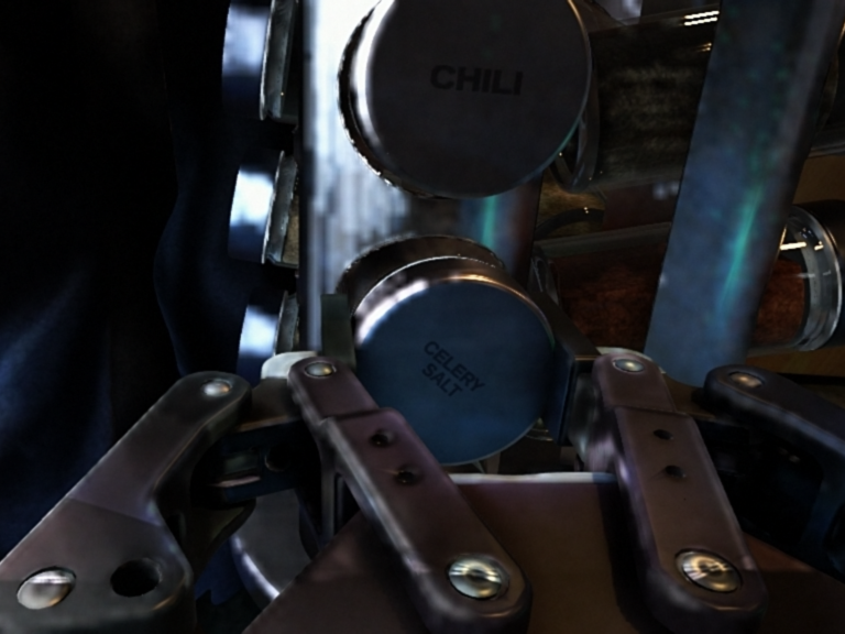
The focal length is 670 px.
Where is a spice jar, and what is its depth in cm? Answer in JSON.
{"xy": [836, 266], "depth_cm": 18.1}
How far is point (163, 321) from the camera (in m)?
0.366
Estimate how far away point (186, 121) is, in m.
0.348
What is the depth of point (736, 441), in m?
0.118
